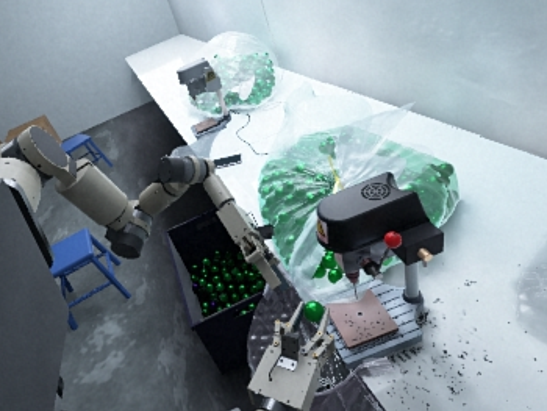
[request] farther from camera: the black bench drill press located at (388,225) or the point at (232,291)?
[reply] the point at (232,291)
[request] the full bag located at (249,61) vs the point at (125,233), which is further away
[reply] the full bag located at (249,61)
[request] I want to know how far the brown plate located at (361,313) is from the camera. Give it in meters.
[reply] approx. 0.83 m
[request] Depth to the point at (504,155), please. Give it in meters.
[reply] approx. 1.19 m
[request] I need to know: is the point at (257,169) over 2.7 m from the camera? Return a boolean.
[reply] false
